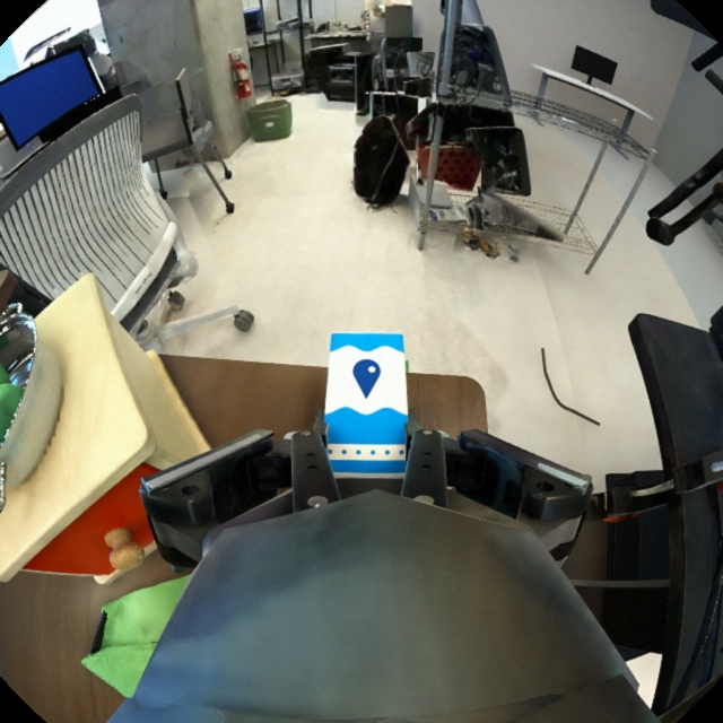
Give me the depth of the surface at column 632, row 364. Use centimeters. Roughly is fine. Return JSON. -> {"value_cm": 110}
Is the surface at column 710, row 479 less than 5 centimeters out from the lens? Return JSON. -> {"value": false}
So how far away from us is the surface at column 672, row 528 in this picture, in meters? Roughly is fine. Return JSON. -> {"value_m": 0.14}
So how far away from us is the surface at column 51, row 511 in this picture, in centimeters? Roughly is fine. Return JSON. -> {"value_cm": 9}
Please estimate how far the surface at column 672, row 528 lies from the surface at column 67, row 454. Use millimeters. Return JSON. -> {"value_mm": 374}
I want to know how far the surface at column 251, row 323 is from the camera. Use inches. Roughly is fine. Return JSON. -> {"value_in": 45}
